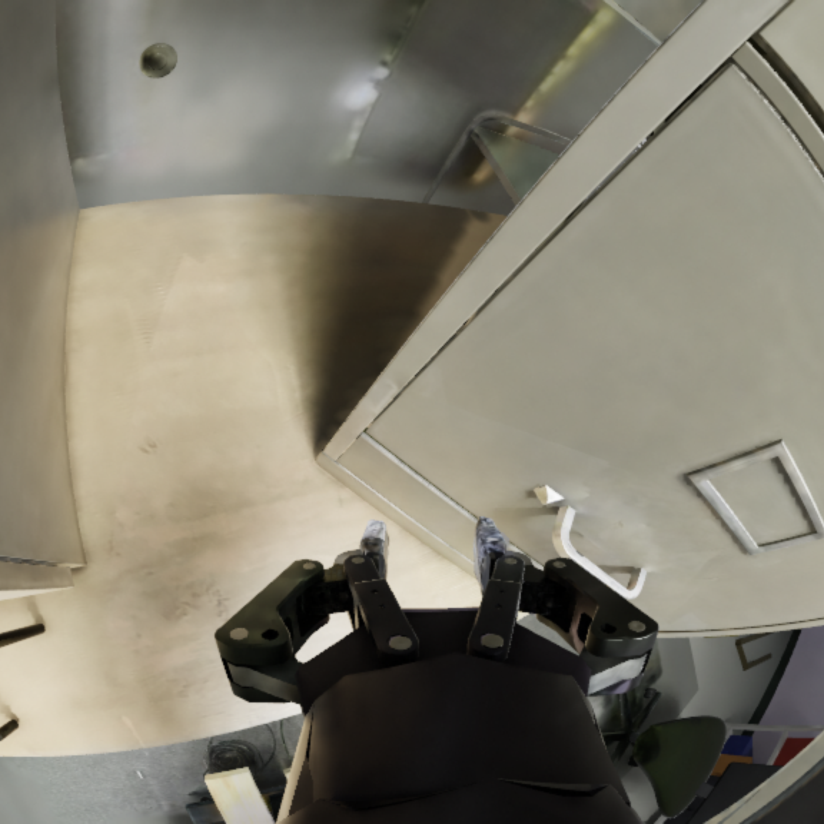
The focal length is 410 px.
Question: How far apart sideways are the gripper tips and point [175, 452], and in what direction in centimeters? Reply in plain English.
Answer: My estimate is 24.3 cm to the left.

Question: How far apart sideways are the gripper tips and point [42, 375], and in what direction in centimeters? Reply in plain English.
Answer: My estimate is 33.7 cm to the left.

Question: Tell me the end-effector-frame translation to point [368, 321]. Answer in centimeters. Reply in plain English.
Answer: Shift 6.6 cm to the left, 12.9 cm up and 32.8 cm forward.

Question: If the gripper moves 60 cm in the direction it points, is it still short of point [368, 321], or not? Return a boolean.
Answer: false

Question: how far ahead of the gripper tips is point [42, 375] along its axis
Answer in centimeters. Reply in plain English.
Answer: Looks like 7.1 cm.

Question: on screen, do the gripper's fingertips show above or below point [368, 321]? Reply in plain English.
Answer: The gripper's fingertips appear below point [368, 321] in the photo.

